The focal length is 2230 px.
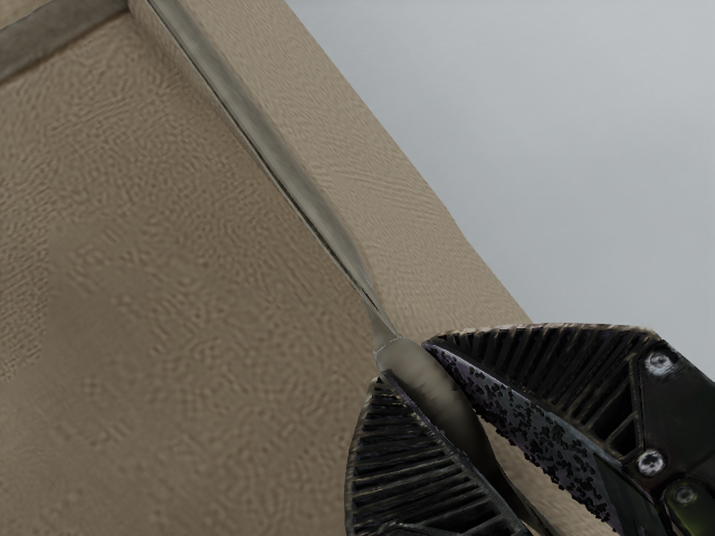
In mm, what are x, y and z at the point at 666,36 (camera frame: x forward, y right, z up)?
(684, 95, 71)

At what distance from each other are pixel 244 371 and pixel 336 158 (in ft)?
0.418

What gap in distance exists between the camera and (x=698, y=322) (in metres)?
0.647

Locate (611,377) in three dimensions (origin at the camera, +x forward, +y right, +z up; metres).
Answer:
(0.429, 0.049, -0.021)

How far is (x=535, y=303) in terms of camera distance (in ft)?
2.132

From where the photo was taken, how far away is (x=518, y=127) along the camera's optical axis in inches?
26.47

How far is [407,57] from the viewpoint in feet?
2.238

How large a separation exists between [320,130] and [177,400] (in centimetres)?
13.2

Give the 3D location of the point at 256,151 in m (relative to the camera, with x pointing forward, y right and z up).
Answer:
(0.496, -0.023, 0.026)

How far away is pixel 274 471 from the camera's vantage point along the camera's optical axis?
626mm

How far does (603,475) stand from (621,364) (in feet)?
0.078

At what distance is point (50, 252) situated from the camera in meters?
0.653

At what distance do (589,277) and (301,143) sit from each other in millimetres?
164

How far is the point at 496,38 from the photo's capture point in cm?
68.4

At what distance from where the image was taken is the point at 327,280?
2.127 feet

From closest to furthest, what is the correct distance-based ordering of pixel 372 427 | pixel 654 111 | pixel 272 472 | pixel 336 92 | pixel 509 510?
pixel 509 510 → pixel 372 427 → pixel 336 92 → pixel 272 472 → pixel 654 111

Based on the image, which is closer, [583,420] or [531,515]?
[583,420]

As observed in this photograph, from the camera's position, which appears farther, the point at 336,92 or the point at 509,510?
the point at 336,92

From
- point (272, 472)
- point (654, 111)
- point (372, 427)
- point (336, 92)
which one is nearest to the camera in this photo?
point (372, 427)

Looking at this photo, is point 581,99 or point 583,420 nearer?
point 583,420

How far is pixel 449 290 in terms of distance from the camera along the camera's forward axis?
1.705 ft

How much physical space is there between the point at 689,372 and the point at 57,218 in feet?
0.919

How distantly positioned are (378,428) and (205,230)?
0.718 feet
